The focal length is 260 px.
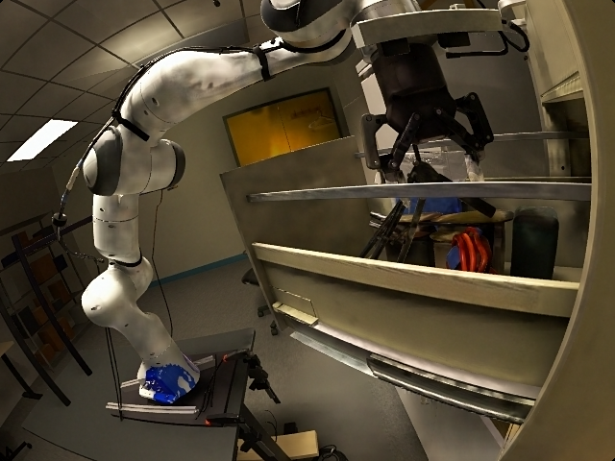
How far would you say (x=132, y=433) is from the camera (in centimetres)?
48.0

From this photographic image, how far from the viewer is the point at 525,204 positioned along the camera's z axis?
1.170ft

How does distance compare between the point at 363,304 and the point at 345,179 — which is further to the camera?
the point at 345,179

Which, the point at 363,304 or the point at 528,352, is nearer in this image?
the point at 528,352

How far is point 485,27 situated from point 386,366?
366 mm

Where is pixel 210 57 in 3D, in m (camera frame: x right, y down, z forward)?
(-0.151, -0.271, 0.330)

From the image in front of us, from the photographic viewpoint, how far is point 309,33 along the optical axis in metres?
0.24

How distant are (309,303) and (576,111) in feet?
1.81

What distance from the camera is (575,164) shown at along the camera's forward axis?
0.28 m

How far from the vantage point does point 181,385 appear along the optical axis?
1.895ft

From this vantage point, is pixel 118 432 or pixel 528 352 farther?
pixel 118 432

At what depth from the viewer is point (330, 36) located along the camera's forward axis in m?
0.26

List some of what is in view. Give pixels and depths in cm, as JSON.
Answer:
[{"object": "small black tripod", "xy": [390, 225], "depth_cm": 38.7}, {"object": "dark green case", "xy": [529, 250], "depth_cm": 28.7}]

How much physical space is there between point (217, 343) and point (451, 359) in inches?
33.53

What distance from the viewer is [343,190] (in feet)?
0.86

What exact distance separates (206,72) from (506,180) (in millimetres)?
528

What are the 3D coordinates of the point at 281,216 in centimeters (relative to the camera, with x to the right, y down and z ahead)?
(-4.6, -2.4, 45.9)

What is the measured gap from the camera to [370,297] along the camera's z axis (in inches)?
10.86
